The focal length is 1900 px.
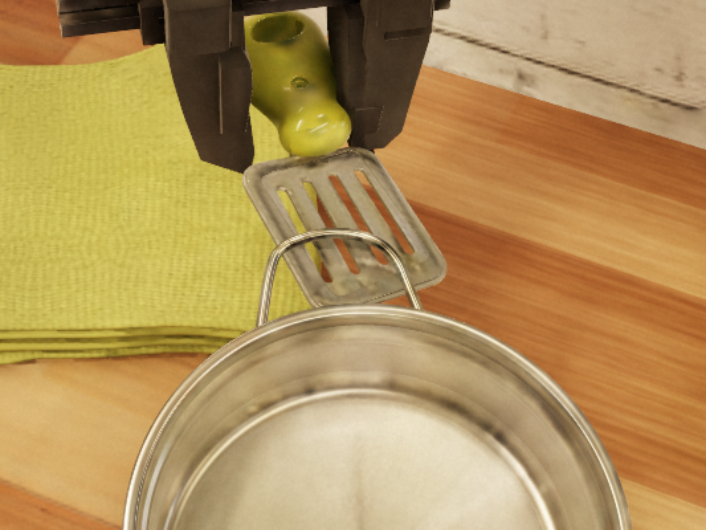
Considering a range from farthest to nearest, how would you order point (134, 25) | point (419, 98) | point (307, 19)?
point (419, 98) → point (307, 19) → point (134, 25)

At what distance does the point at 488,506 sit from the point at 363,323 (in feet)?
0.158

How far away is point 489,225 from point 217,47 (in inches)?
4.50

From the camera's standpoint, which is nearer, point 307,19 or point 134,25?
point 134,25

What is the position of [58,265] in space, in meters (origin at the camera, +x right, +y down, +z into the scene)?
(-0.070, 0.000, 0.449)

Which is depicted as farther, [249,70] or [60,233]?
[60,233]

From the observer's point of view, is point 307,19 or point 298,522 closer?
point 298,522

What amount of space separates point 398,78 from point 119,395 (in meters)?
0.099

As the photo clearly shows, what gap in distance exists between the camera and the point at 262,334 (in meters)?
0.376

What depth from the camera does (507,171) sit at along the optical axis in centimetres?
48.9

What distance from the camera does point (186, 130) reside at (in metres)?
0.479

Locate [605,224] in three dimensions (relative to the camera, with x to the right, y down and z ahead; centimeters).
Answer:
(6.3, -1.0, 47.7)

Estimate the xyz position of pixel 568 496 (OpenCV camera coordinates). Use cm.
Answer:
(4.4, 4.7, 38.7)

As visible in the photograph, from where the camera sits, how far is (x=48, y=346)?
44.0cm

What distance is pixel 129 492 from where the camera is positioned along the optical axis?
0.363 m

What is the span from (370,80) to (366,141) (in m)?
0.017

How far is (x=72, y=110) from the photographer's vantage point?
1.589ft

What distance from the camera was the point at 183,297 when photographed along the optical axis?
17.45 inches

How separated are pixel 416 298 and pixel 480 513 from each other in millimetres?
47

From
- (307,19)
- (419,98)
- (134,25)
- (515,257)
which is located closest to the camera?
(134,25)

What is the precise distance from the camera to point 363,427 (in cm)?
40.0

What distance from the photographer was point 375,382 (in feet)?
1.320

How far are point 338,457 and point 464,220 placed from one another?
10.0 centimetres
